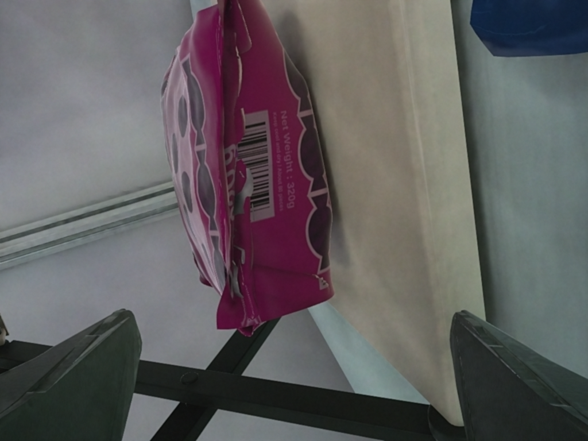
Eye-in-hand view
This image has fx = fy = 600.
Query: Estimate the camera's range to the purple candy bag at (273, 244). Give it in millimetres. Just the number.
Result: 257
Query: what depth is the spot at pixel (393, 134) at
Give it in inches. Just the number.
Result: 8.3
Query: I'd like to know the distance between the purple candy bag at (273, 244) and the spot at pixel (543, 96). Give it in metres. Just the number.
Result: 0.124
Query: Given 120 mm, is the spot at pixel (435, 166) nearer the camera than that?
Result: No.
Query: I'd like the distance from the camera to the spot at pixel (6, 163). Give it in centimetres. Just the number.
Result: 63.1
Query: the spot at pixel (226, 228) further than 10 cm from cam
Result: Yes.
